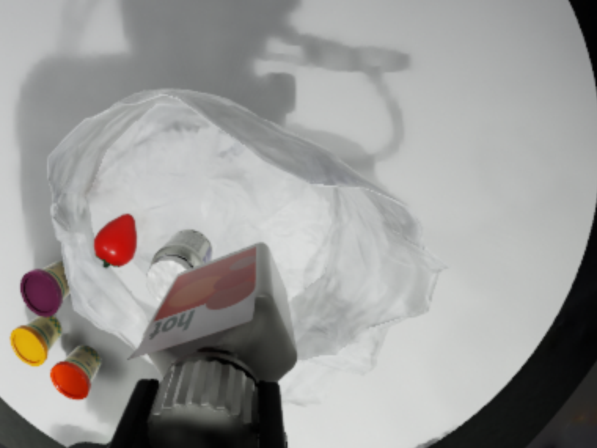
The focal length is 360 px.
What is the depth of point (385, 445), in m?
0.427
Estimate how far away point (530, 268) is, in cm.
34.9
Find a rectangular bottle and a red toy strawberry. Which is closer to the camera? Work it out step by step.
Rectangular bottle: at (253, 323), depth ≈ 11.6 cm
Red toy strawberry: at (113, 235), depth ≈ 31.2 cm
Compare the depths: 11.6 < 31.2
Closer: rectangular bottle
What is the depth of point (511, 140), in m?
0.310
